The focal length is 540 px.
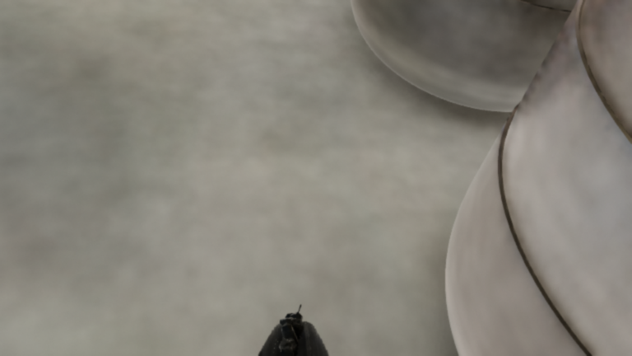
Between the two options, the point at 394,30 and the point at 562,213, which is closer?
the point at 562,213

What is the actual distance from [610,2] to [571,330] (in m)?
0.06

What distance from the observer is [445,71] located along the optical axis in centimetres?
22.1

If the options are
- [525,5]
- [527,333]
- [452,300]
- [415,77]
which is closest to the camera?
[527,333]

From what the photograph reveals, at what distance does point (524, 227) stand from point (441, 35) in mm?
117

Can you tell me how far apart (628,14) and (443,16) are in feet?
0.40

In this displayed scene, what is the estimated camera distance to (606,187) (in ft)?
0.30

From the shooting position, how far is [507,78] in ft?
0.71

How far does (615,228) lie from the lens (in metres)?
0.09

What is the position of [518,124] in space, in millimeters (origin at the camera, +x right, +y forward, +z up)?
(48, 126, 12)

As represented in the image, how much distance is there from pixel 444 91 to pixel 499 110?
0.03m

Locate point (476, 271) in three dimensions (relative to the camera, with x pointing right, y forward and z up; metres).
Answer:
(0.040, 0.133, -0.023)

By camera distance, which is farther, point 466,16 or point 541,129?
point 466,16

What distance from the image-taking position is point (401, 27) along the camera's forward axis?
22.1cm

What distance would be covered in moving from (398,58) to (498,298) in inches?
5.30

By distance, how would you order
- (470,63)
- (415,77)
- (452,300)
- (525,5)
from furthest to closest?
1. (415,77)
2. (470,63)
3. (525,5)
4. (452,300)

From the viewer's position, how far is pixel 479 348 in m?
0.13

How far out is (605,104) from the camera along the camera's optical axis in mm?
92

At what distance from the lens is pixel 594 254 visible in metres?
0.10

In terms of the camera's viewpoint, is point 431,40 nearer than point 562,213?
No

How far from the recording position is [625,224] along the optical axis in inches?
3.49

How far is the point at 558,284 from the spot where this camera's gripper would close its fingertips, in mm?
53

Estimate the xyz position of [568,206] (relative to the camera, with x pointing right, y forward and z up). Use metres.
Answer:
(0.047, 0.101, -0.005)

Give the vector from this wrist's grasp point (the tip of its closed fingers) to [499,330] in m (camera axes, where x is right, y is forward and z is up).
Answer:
(0.046, 0.025, -0.005)
